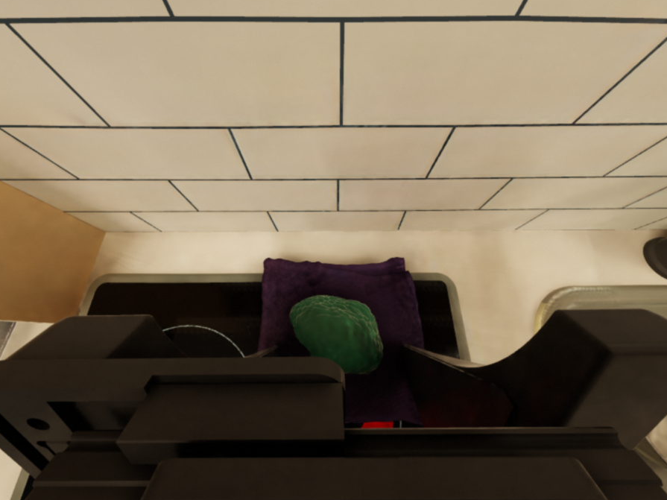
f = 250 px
Estimate the extra distance from the camera to pixel (0, 451) compared with the green broccoli @ (338, 324). Tell me briefly.
Roughly 3.5 cm.
Order pixel (593, 249) and pixel (267, 355) by distance to the camera: which is closest? Tell me briefly.
Going with pixel (267, 355).
Estimate the camera's range to pixel (158, 109). Tell me briefly.
About 9.4 cm from the camera.
Can you tell how far pixel (613, 225) is from the camera? Tell me briefly.
About 20.3 cm from the camera.
Depth estimate for pixel (217, 310), please. Answer in a sentence.
That's 18.0 cm.
depth of pixel (454, 293)
Tell me briefly.
About 18.6 cm from the camera.
Straight-line distance, pixel (454, 293) to pixel (217, 310)? Answer in a sentence.
I'd say 17.4 cm.
